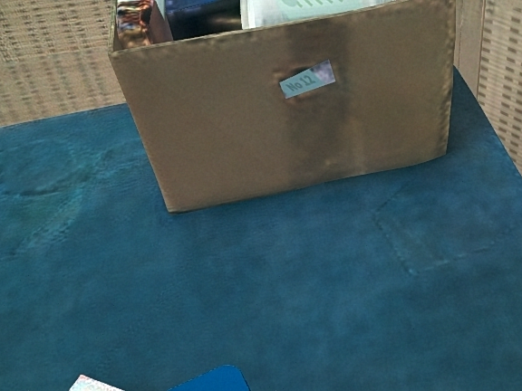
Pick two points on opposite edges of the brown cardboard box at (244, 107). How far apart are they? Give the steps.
Actual size ≈ 23.6 cm
Endpoints: (128, 107), (450, 107)
Size in the image = 450 − 128 = 322 px
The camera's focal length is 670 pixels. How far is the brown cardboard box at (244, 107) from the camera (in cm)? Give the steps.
Depth = focal length × actual size ÷ size in the image = 670 × 23.6 ÷ 322 = 49.1 cm
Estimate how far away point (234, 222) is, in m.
0.525
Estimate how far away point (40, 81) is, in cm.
127.7
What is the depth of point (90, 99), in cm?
131.2
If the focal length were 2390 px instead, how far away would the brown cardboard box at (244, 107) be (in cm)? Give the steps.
Depth = focal length × actual size ÷ size in the image = 2390 × 23.6 ÷ 322 = 175.2 cm
